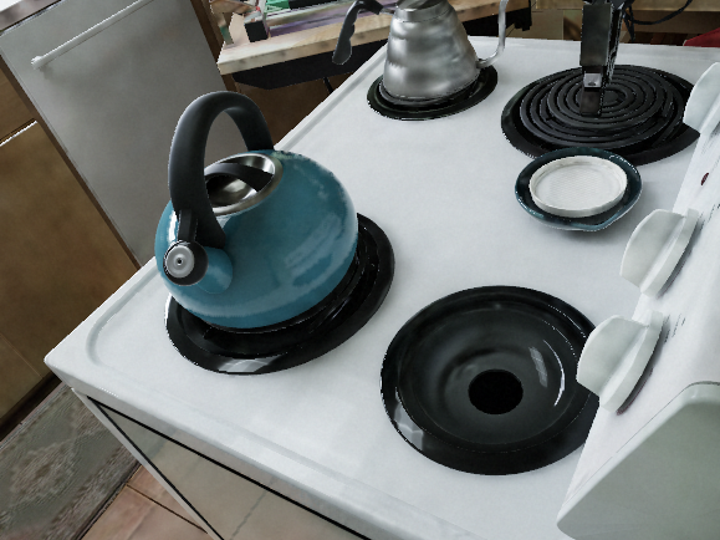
For a 10 in opening, is the blue kettle @ (307, 240) narrow enough?
yes

Pick the nearer of the small white dish @ (551, 184) and the blue kettle @ (307, 240).
the blue kettle

